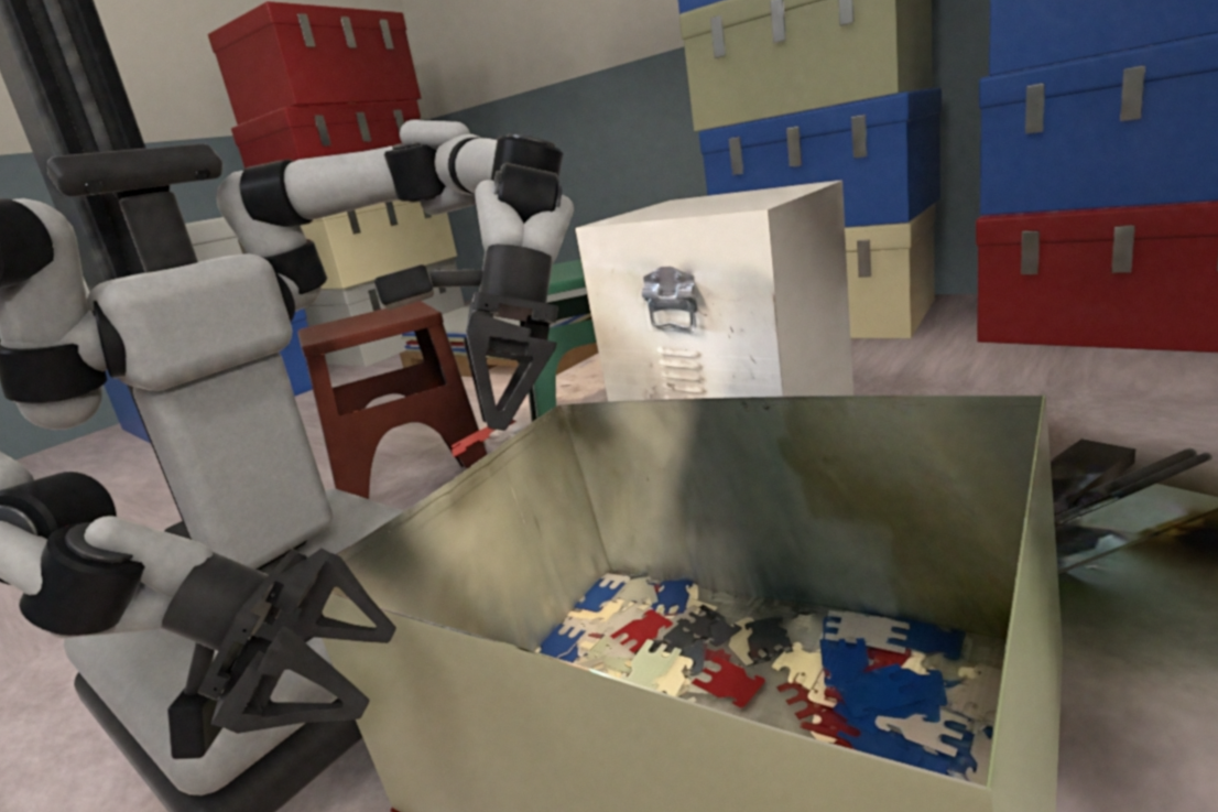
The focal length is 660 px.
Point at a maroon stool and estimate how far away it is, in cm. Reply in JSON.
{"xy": [427, 399], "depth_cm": 141.5}
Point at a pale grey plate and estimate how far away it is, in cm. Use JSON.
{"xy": [870, 625], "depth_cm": 86.4}
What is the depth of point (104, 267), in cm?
85.8
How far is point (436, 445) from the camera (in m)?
1.956
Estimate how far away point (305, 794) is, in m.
0.865
